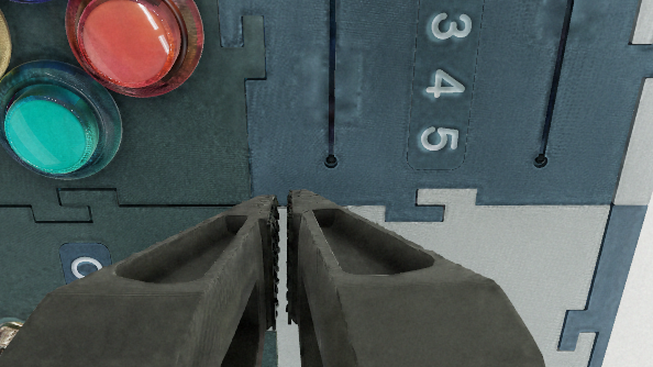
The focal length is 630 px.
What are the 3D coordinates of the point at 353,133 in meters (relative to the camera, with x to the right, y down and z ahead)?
(0.007, -0.013, 0.165)

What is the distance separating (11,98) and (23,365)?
0.354 ft

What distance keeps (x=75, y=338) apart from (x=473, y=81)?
0.119m

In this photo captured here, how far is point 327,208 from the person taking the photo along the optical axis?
0.118m

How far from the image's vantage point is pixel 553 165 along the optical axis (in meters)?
0.171

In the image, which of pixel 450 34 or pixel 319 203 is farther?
pixel 450 34

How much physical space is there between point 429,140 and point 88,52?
3.47 inches

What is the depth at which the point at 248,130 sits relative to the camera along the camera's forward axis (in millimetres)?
164

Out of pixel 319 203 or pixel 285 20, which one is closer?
pixel 319 203

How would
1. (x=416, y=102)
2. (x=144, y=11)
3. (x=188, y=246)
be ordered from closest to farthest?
(x=188, y=246)
(x=144, y=11)
(x=416, y=102)

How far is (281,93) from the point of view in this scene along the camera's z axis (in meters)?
0.159

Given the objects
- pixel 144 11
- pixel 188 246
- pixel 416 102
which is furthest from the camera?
pixel 416 102

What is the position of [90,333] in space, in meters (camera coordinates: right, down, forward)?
(-0.026, 0.017, 0.069)

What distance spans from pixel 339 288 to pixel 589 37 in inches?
4.37

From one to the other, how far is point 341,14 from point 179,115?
0.049m

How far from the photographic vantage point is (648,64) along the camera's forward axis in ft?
0.519

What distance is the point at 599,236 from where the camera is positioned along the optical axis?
0.601ft

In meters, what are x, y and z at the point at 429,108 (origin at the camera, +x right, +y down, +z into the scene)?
(0.026, -0.019, 0.162)

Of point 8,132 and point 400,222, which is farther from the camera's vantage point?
point 400,222

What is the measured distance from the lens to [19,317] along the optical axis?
0.193 metres

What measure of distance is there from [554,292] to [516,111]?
62 mm

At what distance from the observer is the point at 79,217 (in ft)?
0.577

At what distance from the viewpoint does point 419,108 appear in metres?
0.162
